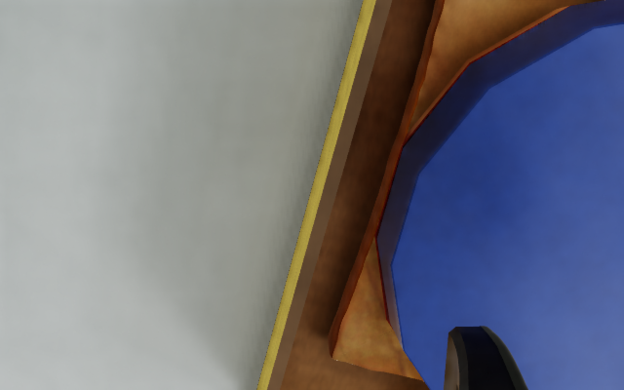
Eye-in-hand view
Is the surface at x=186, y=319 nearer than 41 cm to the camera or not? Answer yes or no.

Yes

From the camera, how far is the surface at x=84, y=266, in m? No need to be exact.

~0.20 m

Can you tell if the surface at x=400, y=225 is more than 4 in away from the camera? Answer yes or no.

Yes

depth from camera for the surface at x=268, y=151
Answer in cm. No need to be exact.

~19 cm

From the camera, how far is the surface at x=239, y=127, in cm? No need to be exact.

~19 cm

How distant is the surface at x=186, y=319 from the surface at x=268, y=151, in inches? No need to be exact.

~2 in

